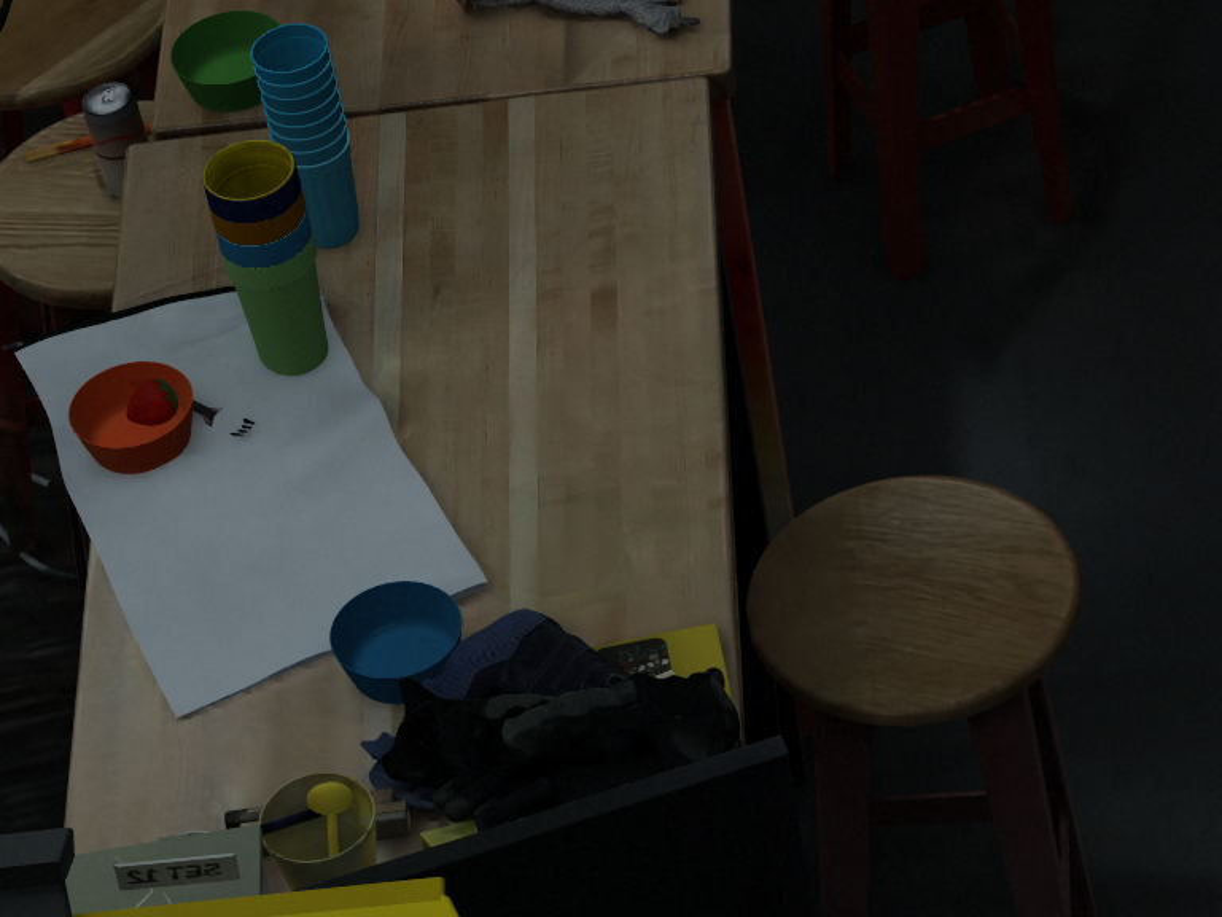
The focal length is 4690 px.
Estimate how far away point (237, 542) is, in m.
4.322
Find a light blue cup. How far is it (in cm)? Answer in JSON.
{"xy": [304, 46], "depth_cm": 451.3}
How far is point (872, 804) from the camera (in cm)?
504.8
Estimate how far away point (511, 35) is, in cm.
482.2
